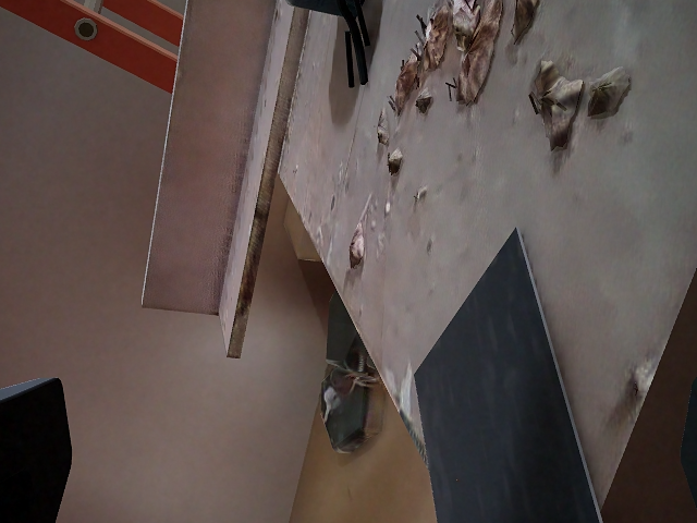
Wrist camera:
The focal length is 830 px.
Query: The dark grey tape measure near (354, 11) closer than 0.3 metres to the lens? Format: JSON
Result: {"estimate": false}
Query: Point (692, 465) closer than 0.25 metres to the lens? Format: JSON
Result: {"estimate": true}
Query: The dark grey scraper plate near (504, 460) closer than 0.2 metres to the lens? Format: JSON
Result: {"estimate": false}
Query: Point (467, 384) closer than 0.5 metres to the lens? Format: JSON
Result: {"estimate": true}
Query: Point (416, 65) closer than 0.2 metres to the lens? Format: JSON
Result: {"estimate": false}
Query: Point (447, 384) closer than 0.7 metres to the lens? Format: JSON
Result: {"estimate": true}
